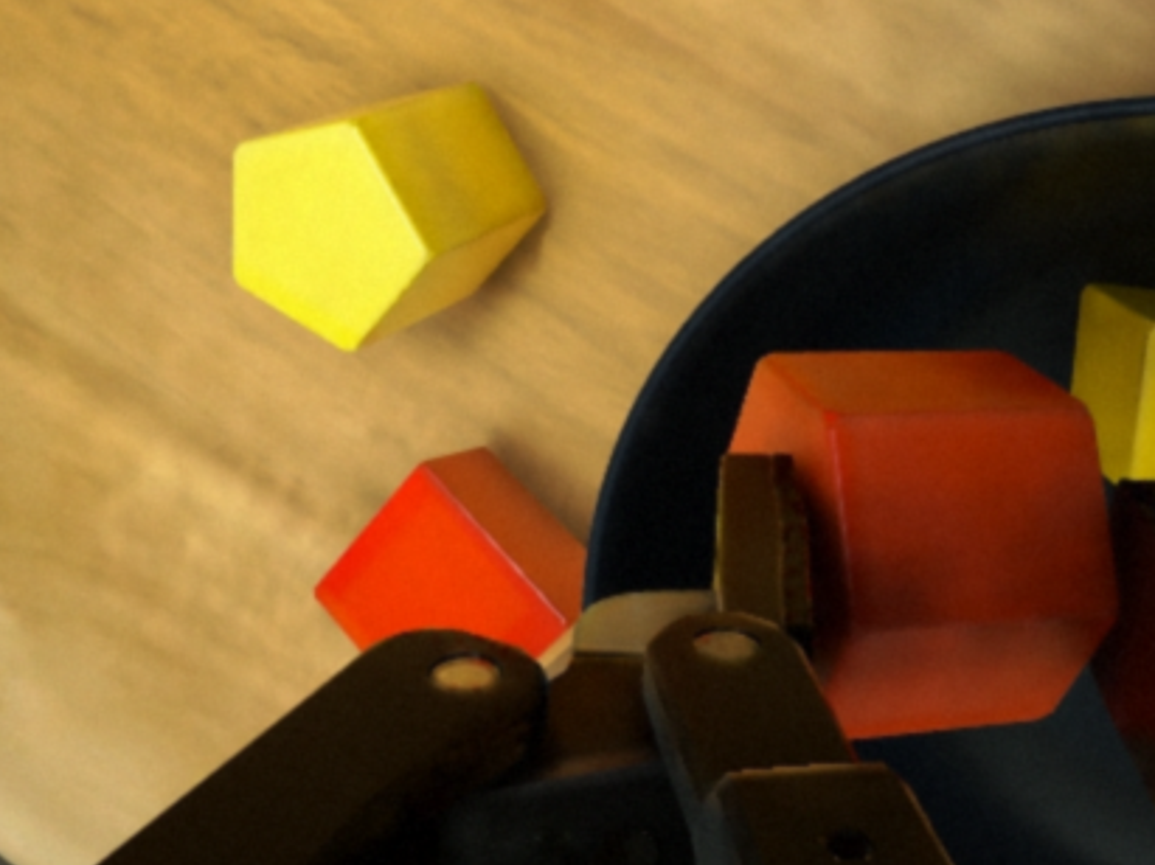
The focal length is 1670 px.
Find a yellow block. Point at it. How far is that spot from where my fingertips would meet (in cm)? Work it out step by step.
Where the fingertips would meet: at (944, 556), depth ~ 16.8 cm
Yellow block: at (341, 268), depth ~ 27.6 cm
Ahead = object depth - fingertip depth = 27.6 - 16.8 = 10.8 cm
Right of the fingertips ~ -8.4 cm
Down from the fingertips ~ -3.6 cm
Distance = sqrt(ahead**2 + right**2 + down**2) = sqrt(10.8**2 + (-8.4)**2 + (-3.6)**2) = 14.1 cm
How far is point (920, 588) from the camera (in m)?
0.15
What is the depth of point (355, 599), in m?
0.31
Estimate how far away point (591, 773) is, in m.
0.11
